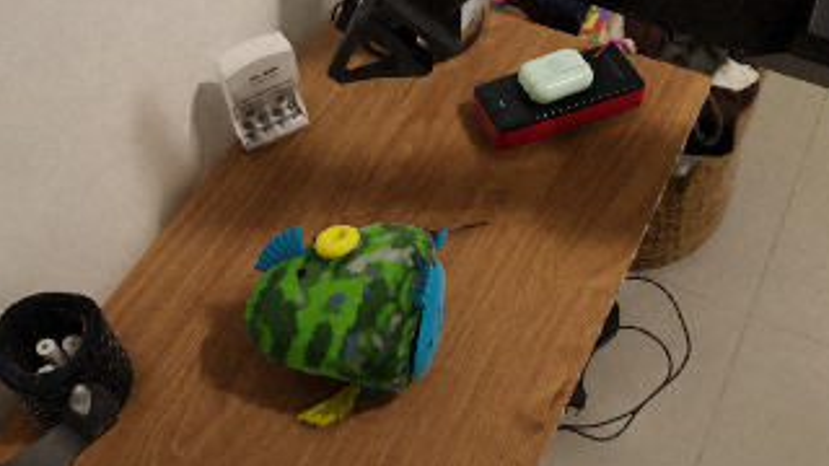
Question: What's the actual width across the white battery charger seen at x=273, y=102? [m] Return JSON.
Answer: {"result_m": 0.070}

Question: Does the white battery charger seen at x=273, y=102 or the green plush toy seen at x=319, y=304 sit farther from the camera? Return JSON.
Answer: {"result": "white battery charger"}

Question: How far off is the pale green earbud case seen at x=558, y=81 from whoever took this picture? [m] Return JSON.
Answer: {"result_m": 0.806}

